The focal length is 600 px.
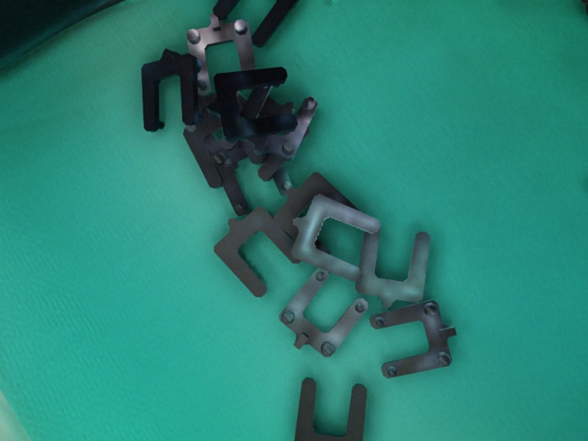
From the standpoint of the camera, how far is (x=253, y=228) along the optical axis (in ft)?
0.66

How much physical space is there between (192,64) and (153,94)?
0.061ft

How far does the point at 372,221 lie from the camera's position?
0.19 metres

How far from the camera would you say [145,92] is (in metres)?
0.21

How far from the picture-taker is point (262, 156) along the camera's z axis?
19.9 centimetres

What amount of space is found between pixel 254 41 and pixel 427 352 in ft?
0.40

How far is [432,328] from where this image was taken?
0.20m

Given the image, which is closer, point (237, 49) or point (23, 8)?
point (23, 8)

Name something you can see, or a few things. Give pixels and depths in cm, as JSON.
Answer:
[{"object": "black clip", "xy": [257, 129], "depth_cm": 18.6}]

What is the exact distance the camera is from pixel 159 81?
8.12 inches

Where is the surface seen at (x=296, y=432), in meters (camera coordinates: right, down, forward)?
(0.001, 0.070, 0.198)

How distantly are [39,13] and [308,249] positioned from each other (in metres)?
0.12

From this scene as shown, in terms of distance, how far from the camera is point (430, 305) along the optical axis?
19.8 centimetres

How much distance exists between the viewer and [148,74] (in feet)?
0.68

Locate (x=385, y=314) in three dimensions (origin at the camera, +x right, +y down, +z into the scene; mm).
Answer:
(31, 32, 202)
